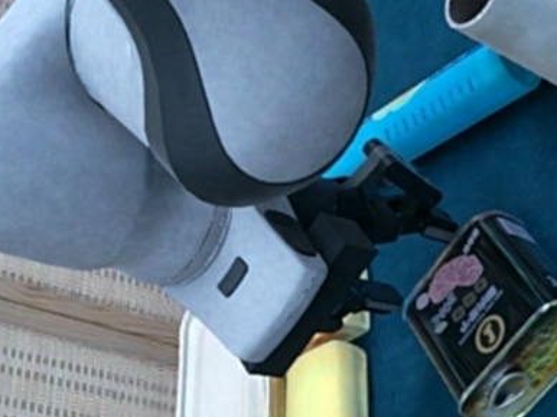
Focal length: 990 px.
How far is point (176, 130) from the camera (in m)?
0.36
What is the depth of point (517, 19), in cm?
60.3
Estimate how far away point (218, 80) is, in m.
0.35
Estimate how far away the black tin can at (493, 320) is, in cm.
60.4
